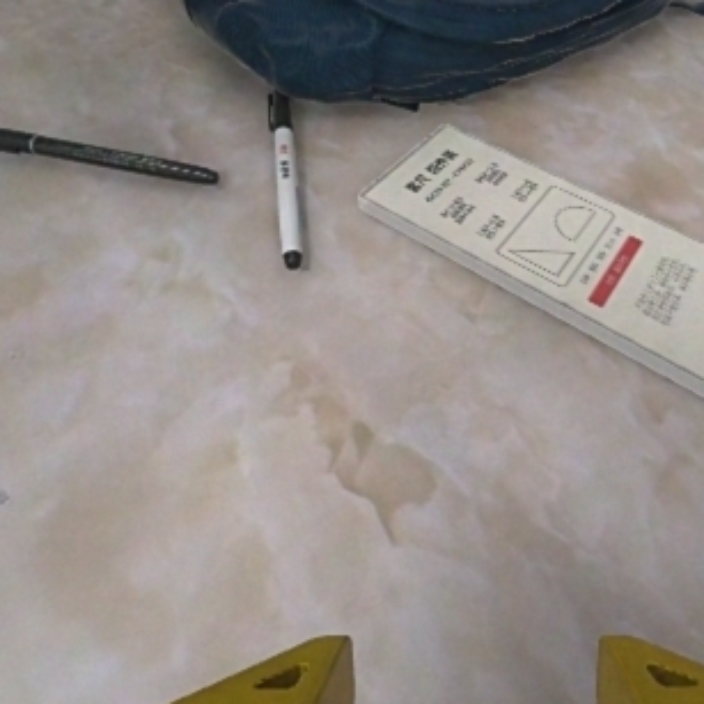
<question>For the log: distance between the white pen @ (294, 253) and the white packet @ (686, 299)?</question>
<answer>0.178 m</answer>
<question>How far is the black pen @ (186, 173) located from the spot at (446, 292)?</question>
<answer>0.147 m</answer>
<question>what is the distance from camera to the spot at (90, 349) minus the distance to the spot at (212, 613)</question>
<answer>0.056 m</answer>
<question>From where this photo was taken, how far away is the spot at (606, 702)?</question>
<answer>0.082 m</answer>
